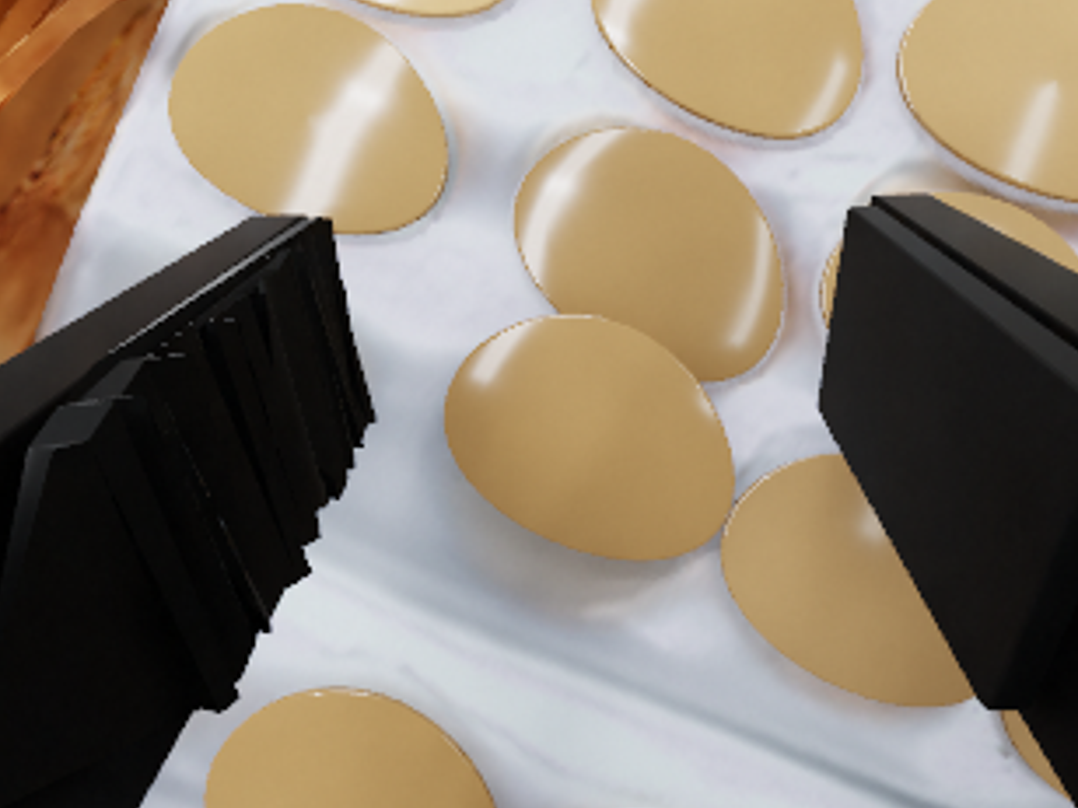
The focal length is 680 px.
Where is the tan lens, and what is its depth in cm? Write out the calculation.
Location: (649, 480)
Endpoints: (458, 368), (731, 504)
Span in the image = sqrt((731 - 458)^2 + (504 - 368)^2) = 305 px
True span ≈ 4.9 cm
Distance from the camera = focal length * true span / span in the image = 680 * 4.9 / 305 = 10.9 cm
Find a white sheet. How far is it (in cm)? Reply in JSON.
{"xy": [579, 704], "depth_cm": 11.7}
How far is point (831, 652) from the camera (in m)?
0.109
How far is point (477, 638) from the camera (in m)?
0.119
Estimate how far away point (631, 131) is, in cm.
11.4
